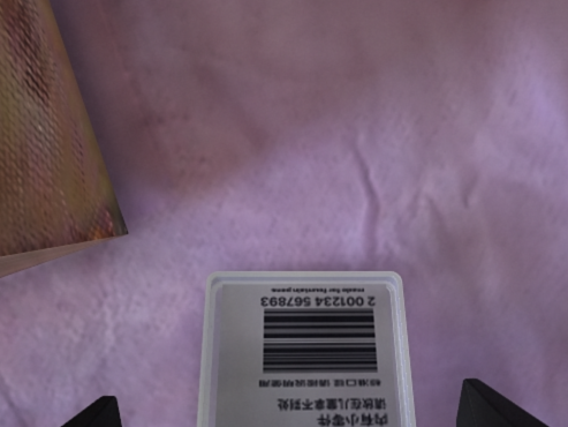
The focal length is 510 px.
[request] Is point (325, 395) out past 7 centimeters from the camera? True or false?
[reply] True
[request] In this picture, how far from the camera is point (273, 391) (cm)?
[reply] Roughly 12.1 centimeters.
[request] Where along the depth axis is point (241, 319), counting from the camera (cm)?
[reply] It's about 12.8 centimeters away.
